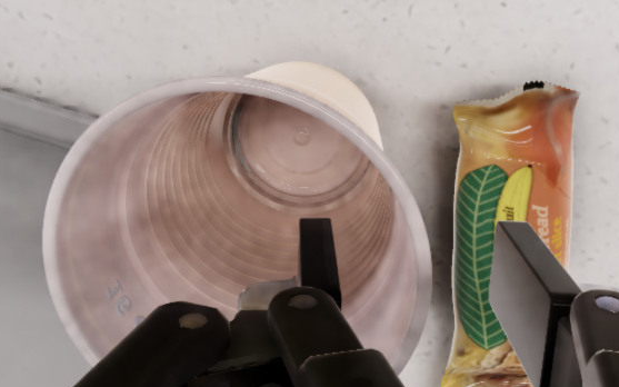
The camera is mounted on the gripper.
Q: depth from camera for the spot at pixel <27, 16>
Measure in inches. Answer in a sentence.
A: Looking through the camera, the spot at pixel <27, 16> is about 11.1 inches away.
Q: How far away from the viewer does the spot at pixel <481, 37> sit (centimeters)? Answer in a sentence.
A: Seen from the camera, the spot at pixel <481, 37> lies at a depth of 26.3 centimeters.
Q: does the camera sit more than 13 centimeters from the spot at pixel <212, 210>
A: Yes.
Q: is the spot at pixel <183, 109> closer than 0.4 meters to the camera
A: Yes.
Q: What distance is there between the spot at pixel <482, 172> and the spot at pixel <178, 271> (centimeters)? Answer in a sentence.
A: The direct distance between the spot at pixel <482, 172> and the spot at pixel <178, 271> works out to 10.7 centimeters.
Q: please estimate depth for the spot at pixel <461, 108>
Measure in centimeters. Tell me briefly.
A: The spot at pixel <461, 108> sits 25.6 centimeters from the camera.
